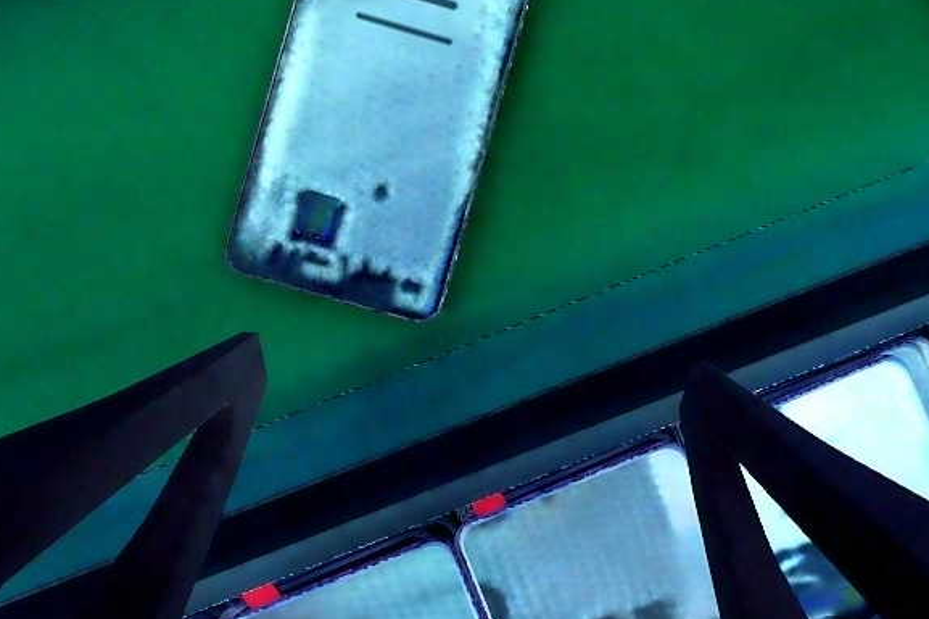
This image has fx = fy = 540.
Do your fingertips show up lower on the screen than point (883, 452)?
no
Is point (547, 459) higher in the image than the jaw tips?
no
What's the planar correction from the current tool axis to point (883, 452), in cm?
right 12.3 centimetres and down 5.9 centimetres
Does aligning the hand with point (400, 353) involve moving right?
no
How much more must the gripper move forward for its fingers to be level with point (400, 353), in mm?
63 millimetres
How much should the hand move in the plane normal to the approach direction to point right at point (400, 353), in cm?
left 3.2 centimetres and down 5.1 centimetres
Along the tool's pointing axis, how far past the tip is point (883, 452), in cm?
2.8 centimetres
